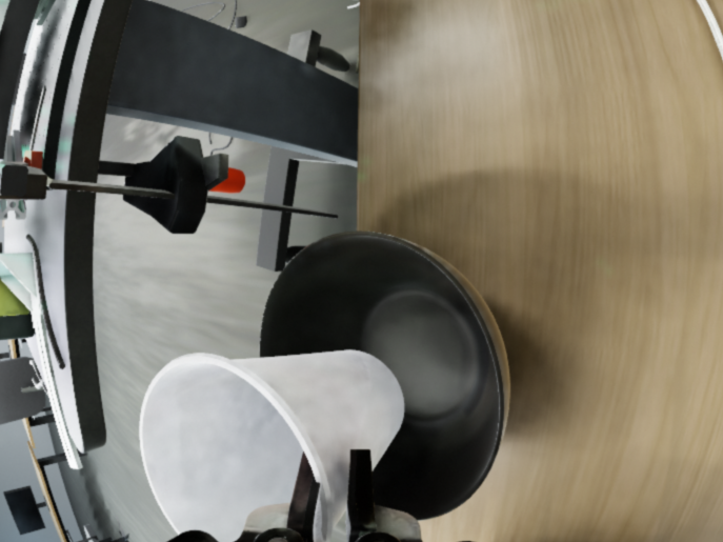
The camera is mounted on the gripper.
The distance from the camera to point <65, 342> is 18.8 centimetres.
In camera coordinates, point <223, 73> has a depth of 33.8 centimetres.
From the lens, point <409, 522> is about 9.0 centimetres away.
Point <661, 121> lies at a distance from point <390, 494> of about 27.6 centimetres.
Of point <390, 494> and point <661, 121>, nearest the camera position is point <661, 121>.
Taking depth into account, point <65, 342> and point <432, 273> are 22.8 centimetres apart.
